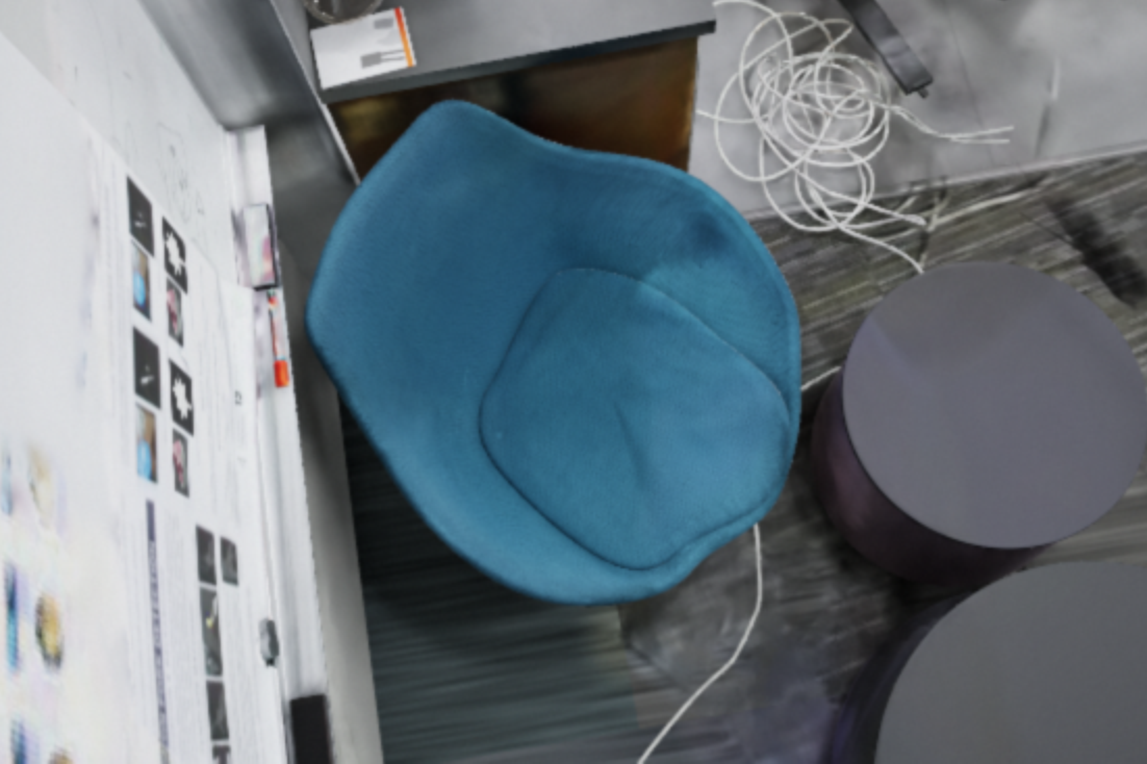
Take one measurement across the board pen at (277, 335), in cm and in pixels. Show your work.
True size ≈ 14.8 cm
Endpoints: (273, 289), (282, 386)
Size in pixels = sqrt((282 - 273)^2 + (386 - 289)^2) = 97 px
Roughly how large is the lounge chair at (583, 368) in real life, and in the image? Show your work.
True size ≈ 85.4 cm
Endpoints: (376, 162), (745, 530)
Size in pixels = sqrt((745 - 376)^2 + (530 - 162)^2) = 521 px
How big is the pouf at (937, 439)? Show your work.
True size ≈ 61.6 cm
Endpoints: (824, 509), (1119, 329)
Size in pixels = sqrt((1119 - 824)^2 + (509 - 329)^2) = 346 px
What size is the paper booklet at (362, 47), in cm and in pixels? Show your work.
True size ≈ 14.5 cm
Endpoints: (316, 59), (409, 36)
Size in pixels = sqrt((409 - 316)^2 + (59 - 36)^2) = 96 px
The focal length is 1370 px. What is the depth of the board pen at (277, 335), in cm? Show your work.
Depth = focal length * true size / size in pixels = 1370 * 14.8 / 97 = 209.0 cm
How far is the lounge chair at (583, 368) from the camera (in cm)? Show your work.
Depth = focal length * true size / size in pixels = 1370 * 85.4 / 521 = 224.6 cm
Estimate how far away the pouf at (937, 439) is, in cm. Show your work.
Depth = focal length * true size / size in pixels = 1370 * 61.6 / 346 = 243.9 cm
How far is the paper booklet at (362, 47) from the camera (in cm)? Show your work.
Depth = focal length * true size / size in pixels = 1370 * 14.5 / 96 = 206.9 cm
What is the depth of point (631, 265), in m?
2.44
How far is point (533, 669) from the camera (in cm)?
262.5
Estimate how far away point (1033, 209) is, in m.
2.83
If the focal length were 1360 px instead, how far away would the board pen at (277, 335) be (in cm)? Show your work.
Depth = focal length * true size / size in pixels = 1360 * 14.8 / 97 = 207.5 cm
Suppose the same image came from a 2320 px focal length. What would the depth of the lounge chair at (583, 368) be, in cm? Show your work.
Depth = focal length * true size / size in pixels = 2320 * 85.4 / 521 = 380.3 cm
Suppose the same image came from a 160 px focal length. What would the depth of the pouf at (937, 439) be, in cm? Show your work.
Depth = focal length * true size / size in pixels = 160 * 61.6 / 346 = 28.5 cm
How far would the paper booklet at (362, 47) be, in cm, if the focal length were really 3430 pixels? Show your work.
Depth = focal length * true size / size in pixels = 3430 * 14.5 / 96 = 518.1 cm
